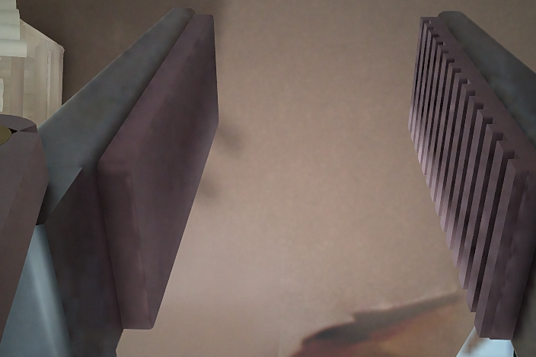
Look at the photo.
What is the point at x=27, y=81's position relative to the fingertips, in the tool frame?

left: 115 mm, then down: 51 mm, then forward: 141 mm

Gripper aimed at the point at x=23, y=44, within 30 mm?

nope

What distance lies between the point at x=37, y=34 and the tips of the gripper?

180 mm

how far away is the point at x=23, y=44 from the camera in this shot

165 mm

